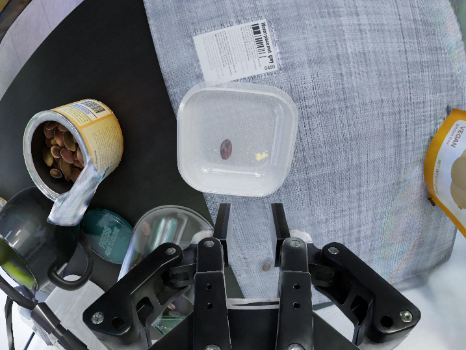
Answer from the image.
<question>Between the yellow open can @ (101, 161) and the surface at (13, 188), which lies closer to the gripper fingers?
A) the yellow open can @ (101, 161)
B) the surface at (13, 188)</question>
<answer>A</answer>
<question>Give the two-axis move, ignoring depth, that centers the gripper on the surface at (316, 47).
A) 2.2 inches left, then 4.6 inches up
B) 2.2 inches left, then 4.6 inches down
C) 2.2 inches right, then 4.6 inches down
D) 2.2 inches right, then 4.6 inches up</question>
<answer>D</answer>
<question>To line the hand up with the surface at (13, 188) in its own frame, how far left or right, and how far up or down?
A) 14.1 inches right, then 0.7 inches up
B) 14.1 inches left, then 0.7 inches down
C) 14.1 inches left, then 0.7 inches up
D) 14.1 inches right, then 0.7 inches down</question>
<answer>B</answer>
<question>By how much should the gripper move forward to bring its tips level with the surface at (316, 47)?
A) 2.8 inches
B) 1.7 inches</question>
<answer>A</answer>
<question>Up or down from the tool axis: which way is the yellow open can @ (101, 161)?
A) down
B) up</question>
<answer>B</answer>
